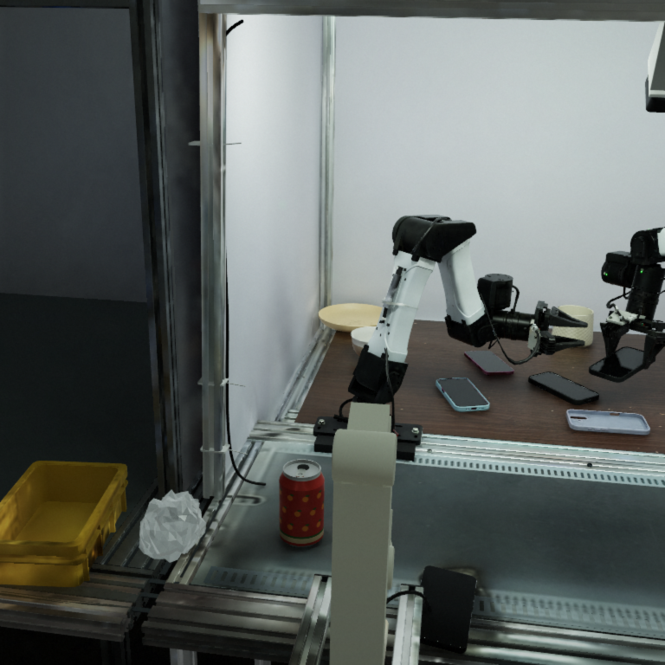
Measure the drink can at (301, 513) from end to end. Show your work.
True size ≈ 12.6 cm
Endpoints: (301, 458), (301, 547)
Apparent size = 547 - 458 = 89 px
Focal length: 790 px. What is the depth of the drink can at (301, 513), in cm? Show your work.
Depth = focal length × true size / apparent size = 790 × 12.6 / 89 = 111.8 cm
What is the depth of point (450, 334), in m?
1.597
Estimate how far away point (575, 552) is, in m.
1.162
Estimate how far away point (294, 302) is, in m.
1.885
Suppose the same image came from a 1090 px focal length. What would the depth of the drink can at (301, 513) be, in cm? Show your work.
Depth = focal length × true size / apparent size = 1090 × 12.6 / 89 = 154.3 cm
